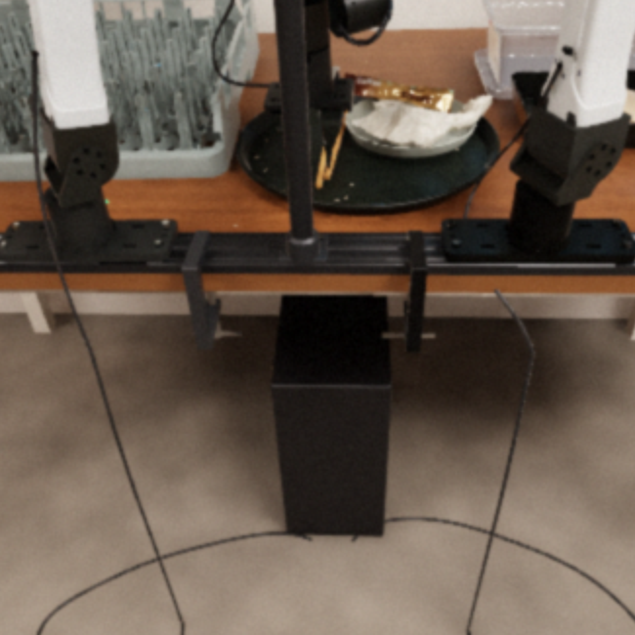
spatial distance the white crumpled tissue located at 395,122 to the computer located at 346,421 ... 18.5 inches
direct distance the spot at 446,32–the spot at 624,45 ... 31.1 inches
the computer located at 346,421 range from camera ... 43.8 inches
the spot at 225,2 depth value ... 49.3 inches
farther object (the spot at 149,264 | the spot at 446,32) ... the spot at 446,32
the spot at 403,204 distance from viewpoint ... 32.3 inches
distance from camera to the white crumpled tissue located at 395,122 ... 37.4 inches
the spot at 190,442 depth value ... 60.0 inches
